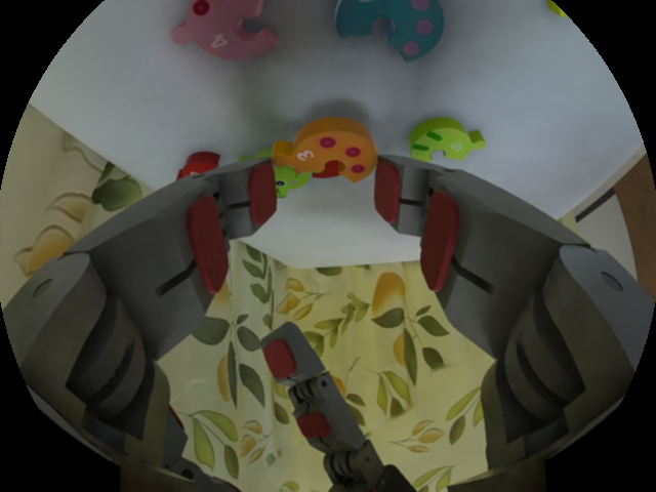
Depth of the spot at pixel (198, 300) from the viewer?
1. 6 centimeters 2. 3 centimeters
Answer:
1. 6 centimeters
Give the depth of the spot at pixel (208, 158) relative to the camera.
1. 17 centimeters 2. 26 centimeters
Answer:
1. 17 centimeters
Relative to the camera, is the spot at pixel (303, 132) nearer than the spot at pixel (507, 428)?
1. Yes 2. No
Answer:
2. No
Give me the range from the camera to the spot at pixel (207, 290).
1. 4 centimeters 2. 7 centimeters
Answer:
2. 7 centimeters
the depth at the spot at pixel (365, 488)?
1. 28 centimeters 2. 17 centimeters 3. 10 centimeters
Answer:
3. 10 centimeters
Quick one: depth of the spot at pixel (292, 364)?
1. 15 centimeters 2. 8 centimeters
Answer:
1. 15 centimeters
